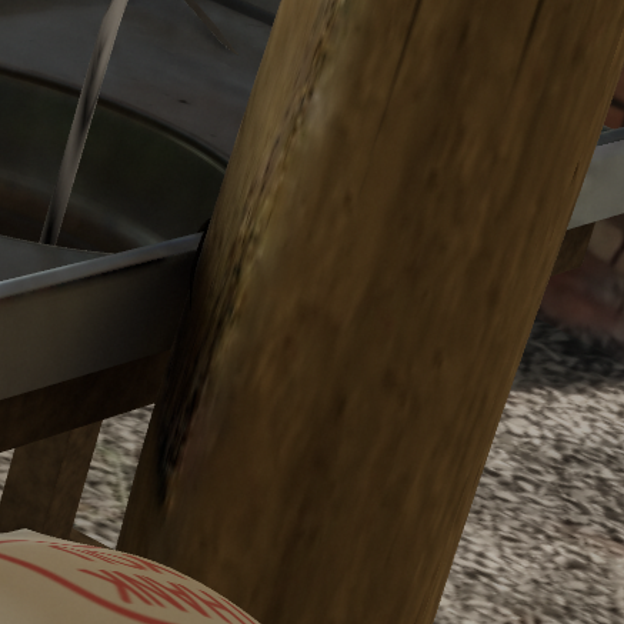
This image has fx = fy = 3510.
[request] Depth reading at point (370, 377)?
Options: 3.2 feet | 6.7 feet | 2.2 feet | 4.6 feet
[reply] 6.7 feet
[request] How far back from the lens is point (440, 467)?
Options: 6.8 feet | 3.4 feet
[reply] 6.8 feet
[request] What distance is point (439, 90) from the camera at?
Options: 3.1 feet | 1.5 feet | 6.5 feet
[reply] 6.5 feet
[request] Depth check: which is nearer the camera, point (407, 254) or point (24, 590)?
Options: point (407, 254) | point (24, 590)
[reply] point (24, 590)
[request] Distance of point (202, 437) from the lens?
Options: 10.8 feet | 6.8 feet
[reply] 6.8 feet
